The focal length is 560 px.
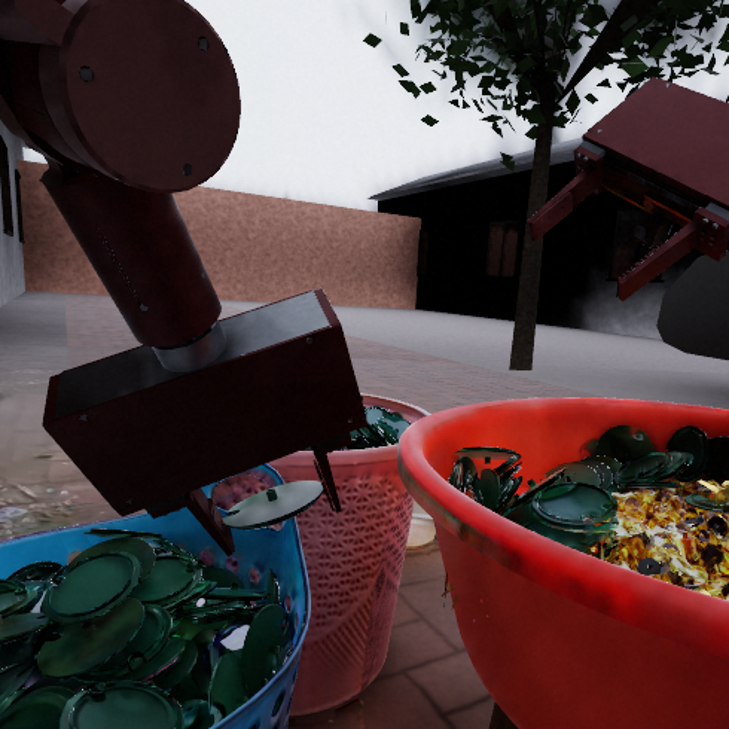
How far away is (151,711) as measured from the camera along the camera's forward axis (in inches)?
14.96

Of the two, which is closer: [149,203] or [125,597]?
[149,203]

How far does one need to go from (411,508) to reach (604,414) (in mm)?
313

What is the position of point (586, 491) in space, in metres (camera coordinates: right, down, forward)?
(0.214, 0.123, 0.515)

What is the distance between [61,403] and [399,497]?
529mm

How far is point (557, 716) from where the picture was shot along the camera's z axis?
37.2 centimetres

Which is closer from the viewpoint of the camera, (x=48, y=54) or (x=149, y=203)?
(x=48, y=54)

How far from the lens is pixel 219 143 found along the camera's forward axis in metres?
0.19

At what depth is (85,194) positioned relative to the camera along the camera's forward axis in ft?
0.78

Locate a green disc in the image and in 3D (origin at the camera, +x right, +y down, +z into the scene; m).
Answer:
(277, 497), at (-0.064, 0.101, 0.417)

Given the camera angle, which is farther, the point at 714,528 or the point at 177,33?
the point at 714,528

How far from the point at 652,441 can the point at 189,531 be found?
63.1cm

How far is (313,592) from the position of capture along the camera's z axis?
0.72 meters

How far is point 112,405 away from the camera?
0.978 feet

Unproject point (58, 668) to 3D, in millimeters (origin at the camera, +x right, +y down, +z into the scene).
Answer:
(-220, 222, 406)

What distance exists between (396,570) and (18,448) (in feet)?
5.31

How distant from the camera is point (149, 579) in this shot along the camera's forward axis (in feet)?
1.70

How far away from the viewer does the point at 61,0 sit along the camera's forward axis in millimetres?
166
